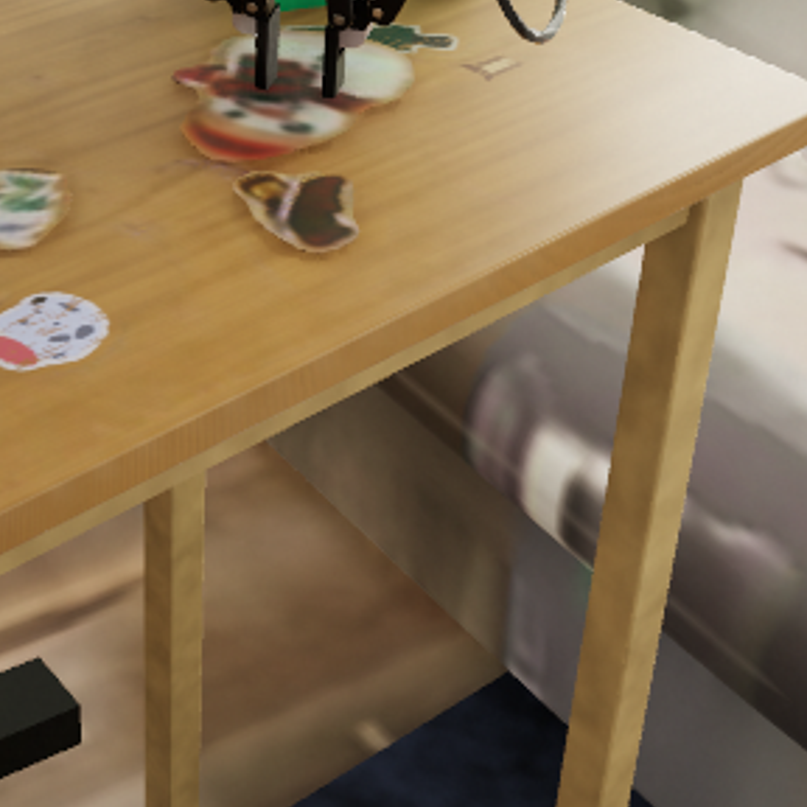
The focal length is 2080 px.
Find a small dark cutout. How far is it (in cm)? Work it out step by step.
Location: (273, 200)
Edge pixels: (252, 212), (352, 212)
Apparent span = 352 − 252 = 100 px
Actual span ≈ 4.4 cm
Depth = focal length × actual span / apparent span = 2080 × 4.4 / 100 = 91.5 cm
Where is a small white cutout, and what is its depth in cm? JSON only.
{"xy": [23, 205], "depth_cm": 91.1}
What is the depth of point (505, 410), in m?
1.820
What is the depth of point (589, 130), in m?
1.003
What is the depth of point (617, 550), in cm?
120.0
